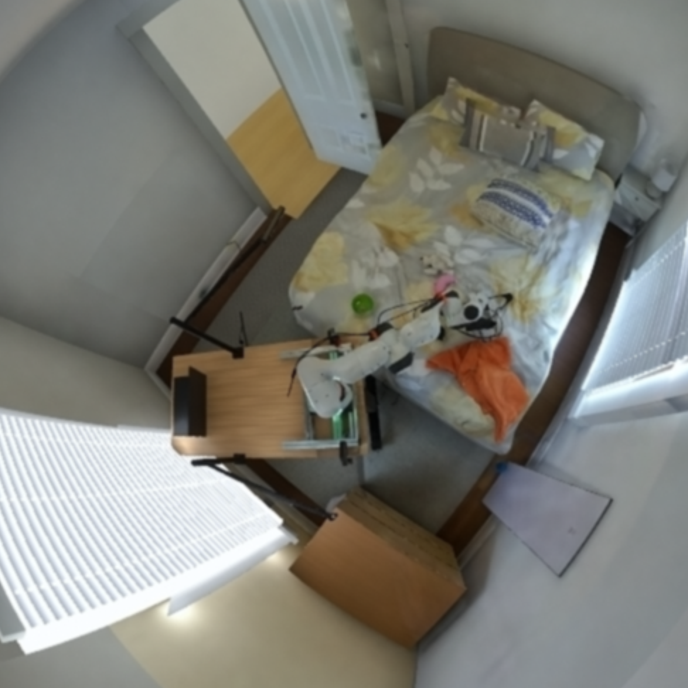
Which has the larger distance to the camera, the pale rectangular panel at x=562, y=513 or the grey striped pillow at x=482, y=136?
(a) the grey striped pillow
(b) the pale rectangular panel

a

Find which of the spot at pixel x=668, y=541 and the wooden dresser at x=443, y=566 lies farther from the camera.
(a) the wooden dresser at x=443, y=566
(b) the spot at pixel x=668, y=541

a

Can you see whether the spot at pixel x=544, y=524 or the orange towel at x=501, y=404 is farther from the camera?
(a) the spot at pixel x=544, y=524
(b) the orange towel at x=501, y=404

b

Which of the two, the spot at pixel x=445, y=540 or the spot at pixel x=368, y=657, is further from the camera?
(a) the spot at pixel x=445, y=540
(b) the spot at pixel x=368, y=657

a

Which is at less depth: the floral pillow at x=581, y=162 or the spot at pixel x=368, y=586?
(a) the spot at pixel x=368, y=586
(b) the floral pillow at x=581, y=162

a

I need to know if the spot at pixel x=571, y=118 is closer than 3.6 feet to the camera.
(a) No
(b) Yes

a

